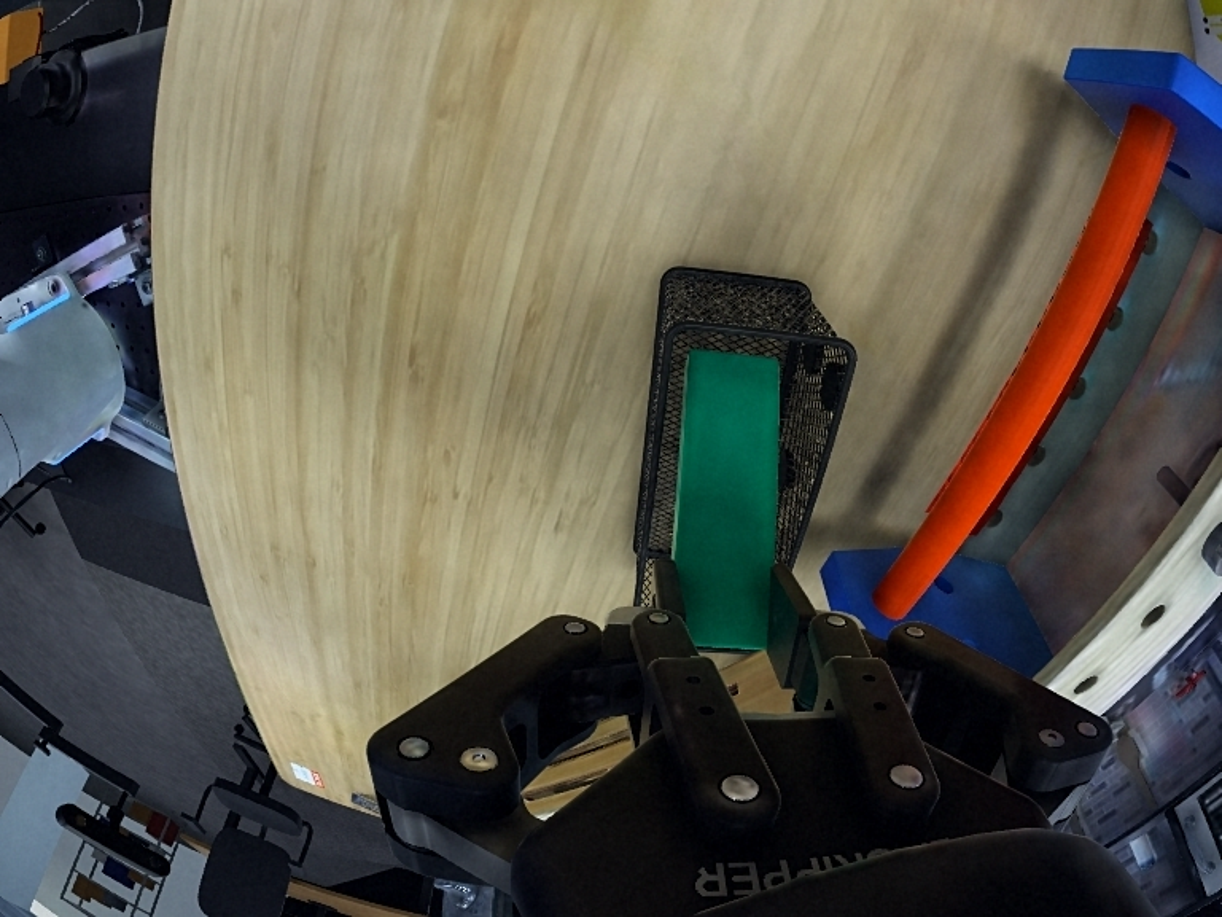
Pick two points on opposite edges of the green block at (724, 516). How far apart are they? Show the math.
Real size ~ 9.0 cm
Edge pixels: (717, 647), (734, 353)
Apparent size = sqrt((734 - 717)**2 + (647 - 353)**2) = 294 px
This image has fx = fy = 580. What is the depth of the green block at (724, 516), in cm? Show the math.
Depth = focal length * real size / apparent size = 580 * 9.0 / 294 = 17.8 cm
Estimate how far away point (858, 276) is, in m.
0.206
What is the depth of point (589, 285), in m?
0.218
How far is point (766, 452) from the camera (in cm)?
17.0
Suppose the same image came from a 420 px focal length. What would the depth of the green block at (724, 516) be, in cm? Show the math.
Depth = focal length * real size / apparent size = 420 * 9.0 / 294 = 12.9 cm
